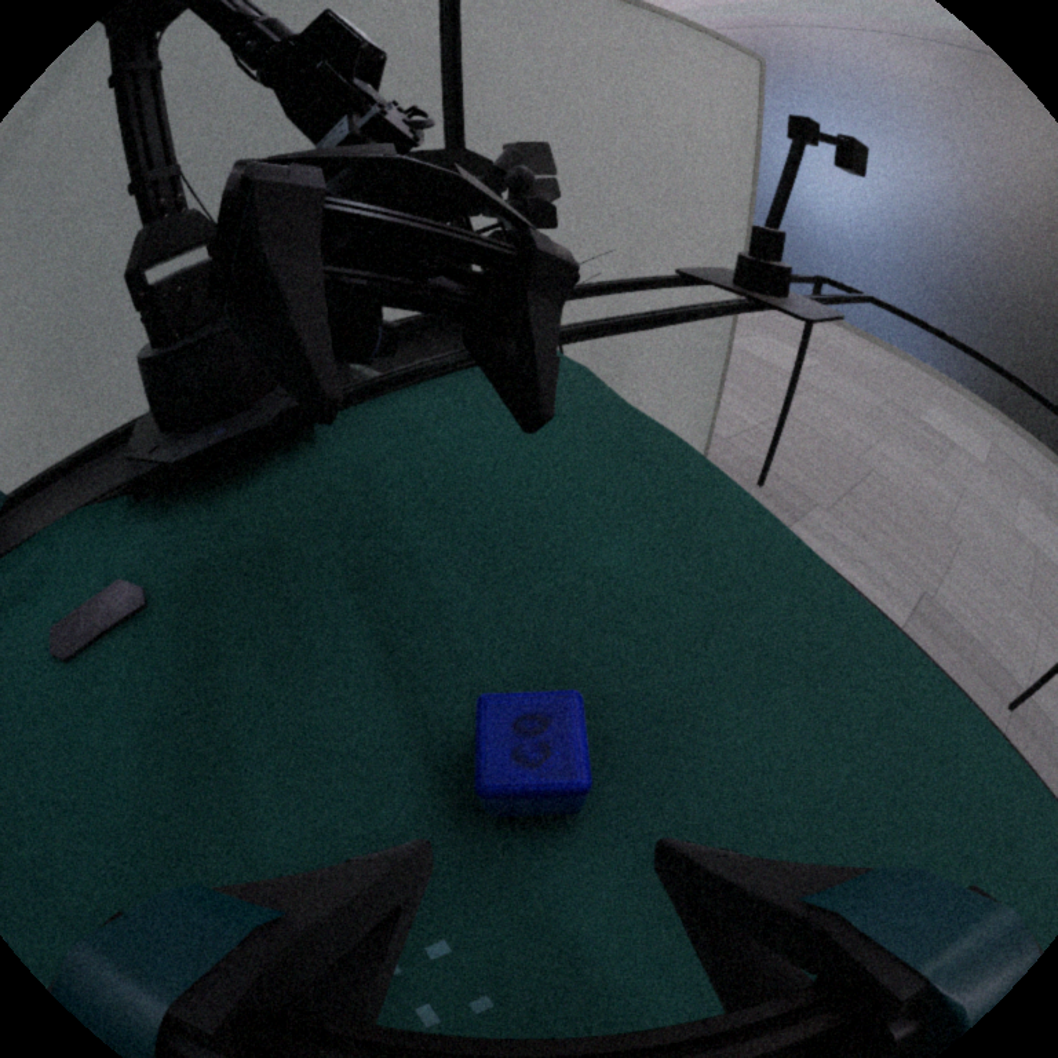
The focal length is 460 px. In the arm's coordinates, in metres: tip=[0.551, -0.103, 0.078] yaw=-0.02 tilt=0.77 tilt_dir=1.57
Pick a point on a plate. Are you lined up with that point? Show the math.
Plate: pixel (76, 623)
Spot straight below the gripper: (542, 863)
Offset right in the image ~ -0.329 m
Offset up in the image ~ 0.090 m
Image right, in the arm's axes = (cos(yaw), sin(yaw)) = (cos(-0.02), sin(-0.02)) = (1.000, -0.020)
Image up, in the arm's axes = (-sin(yaw), cos(yaw)) = (0.020, 1.000)
Move = offset right * image right + offset up * image up = -0.329 * (1.000, -0.020) + 0.090 * (0.020, 1.000) = (-0.327, 0.097) m
Goal = tip + move = (0.551, -0.103) + (-0.327, 0.097) = (0.224, -0.006) m
Distance to move = sqrt((-0.327)**2 + 0.097**2) = 0.341 m
Lined up (within 0.02 m)? 0.341 >= 0.02, so no
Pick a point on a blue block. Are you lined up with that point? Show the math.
Blue block: pixel (510, 765)
Spot straight below the gripper: (542, 863)
Offset right in the image ~ -0.011 m
Offset up in the image ~ 0.031 m
Image right, in the arm's axes = (cos(yaw), sin(yaw)) = (cos(-0.02), sin(-0.02)) = (1.000, -0.020)
Image up, in the arm's axes = (-sin(yaw), cos(yaw)) = (0.020, 1.000)
Move = offset right * image right + offset up * image up = -0.011 * (1.000, -0.020) + 0.031 * (0.020, 1.000) = (-0.010, 0.031) m
Goal = tip + move = (0.551, -0.103) + (-0.010, 0.031) = (0.541, -0.072) m
Distance to move = sqrt((-0.010)**2 + 0.031**2) = 0.033 m
Lined up (within 0.02 m)? 0.033 >= 0.02, so no
